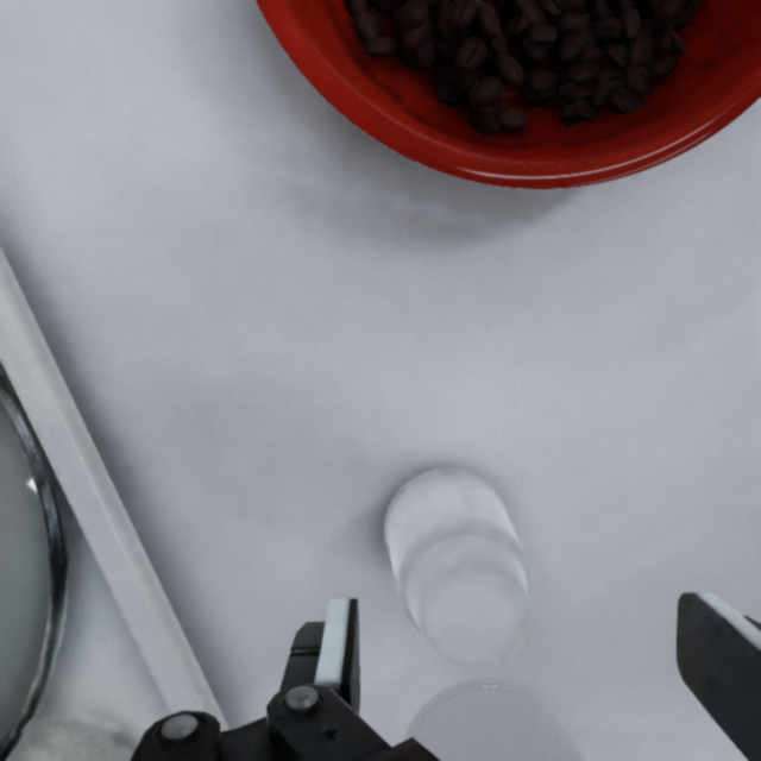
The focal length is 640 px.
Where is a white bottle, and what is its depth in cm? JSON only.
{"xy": [445, 564], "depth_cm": 17.0}
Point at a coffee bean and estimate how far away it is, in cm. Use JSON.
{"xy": [415, 17], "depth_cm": 18.9}
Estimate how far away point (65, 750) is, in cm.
23.9
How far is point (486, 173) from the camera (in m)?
0.167
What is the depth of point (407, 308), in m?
0.228
